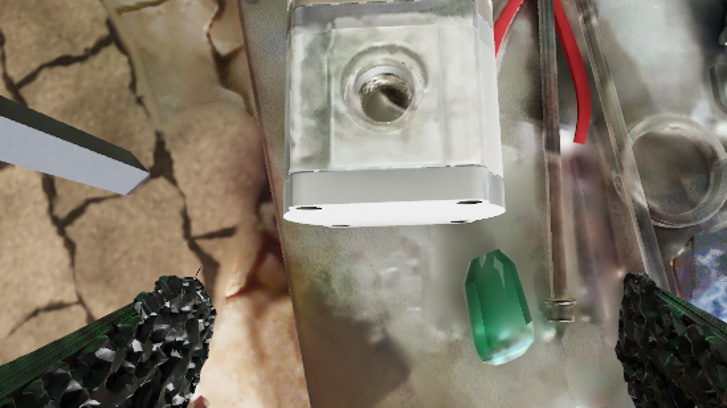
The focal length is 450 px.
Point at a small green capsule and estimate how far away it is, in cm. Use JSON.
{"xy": [510, 334], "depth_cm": 21.3}
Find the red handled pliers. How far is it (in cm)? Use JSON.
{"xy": [579, 66], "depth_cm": 26.3}
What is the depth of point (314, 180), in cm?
17.2
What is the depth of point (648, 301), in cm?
8.8
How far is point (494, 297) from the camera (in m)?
0.217
